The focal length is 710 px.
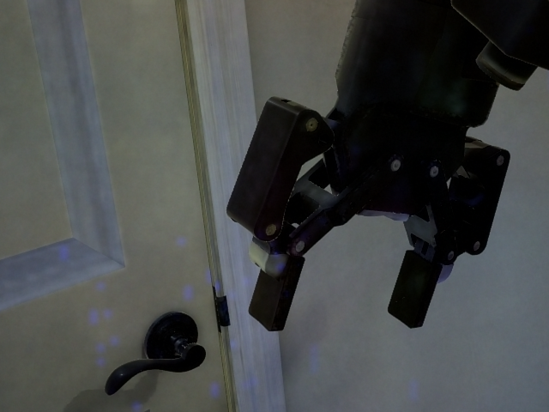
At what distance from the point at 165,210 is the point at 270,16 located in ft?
0.795

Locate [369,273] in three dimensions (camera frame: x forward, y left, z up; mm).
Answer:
(971, -129, -91)

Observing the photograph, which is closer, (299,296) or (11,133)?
(11,133)

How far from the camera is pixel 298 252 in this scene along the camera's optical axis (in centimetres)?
31.8

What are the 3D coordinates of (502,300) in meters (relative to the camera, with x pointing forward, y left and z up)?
(1.190, -0.378, -0.157)

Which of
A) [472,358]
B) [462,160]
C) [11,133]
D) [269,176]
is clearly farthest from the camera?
[472,358]

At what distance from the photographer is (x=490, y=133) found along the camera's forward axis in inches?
42.42

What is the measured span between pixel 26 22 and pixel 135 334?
13.19 inches

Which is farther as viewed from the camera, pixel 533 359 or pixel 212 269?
pixel 533 359

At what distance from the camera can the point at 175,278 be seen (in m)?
0.777

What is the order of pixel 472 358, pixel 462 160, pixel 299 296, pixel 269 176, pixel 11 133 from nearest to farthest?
pixel 269 176, pixel 462 160, pixel 11 133, pixel 299 296, pixel 472 358

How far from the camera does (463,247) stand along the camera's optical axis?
0.388 metres

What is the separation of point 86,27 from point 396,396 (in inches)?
27.63

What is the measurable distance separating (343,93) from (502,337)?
0.997 meters

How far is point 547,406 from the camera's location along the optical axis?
136.2 cm

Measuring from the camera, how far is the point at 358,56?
1.033 ft

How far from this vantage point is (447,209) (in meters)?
0.355

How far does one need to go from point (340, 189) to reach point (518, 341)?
1026 mm

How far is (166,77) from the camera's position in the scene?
2.366ft

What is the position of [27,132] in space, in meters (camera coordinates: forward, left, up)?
(0.644, 0.225, 0.067)

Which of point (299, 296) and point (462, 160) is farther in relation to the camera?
point (299, 296)

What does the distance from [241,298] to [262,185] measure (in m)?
0.540

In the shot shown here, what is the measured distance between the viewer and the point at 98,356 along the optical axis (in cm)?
73.7
